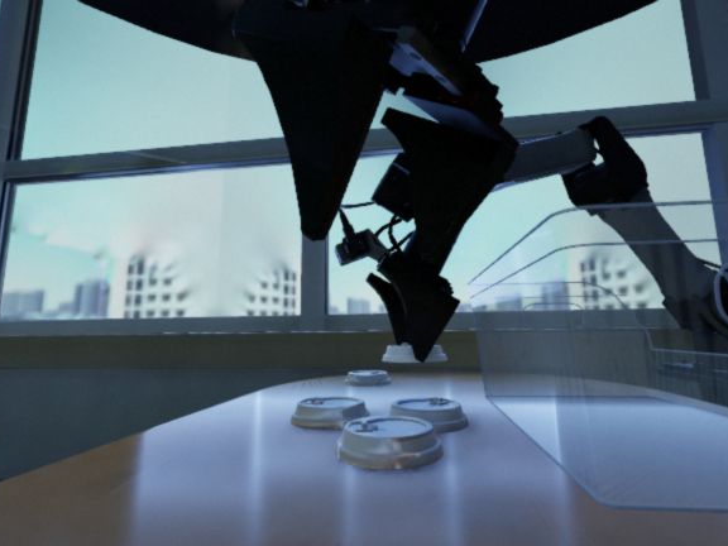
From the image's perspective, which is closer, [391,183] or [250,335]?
[391,183]

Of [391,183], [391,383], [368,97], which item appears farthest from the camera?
[391,383]

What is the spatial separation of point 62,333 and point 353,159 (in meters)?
1.495

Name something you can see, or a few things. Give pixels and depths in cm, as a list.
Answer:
- clear bin (719, 396): 18.1 cm
- lid (359, 441): 25.7 cm

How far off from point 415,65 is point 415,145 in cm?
5.7

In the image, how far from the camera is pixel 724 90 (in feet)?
3.335

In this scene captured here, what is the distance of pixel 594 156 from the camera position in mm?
553

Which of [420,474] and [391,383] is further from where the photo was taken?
[391,383]

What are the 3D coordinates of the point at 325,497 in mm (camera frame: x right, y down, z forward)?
(-21, 123, 206)

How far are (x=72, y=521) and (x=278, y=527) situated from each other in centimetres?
10.3

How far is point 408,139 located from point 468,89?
0.077 meters

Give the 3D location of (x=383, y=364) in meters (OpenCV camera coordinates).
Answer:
(0.047, 0.211, 0.862)

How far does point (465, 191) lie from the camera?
217 millimetres

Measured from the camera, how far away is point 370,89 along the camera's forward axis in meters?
0.141

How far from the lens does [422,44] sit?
15.3cm

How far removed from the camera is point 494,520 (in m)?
0.177

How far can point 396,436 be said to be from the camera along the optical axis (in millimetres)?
253

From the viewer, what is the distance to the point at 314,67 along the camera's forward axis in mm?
142
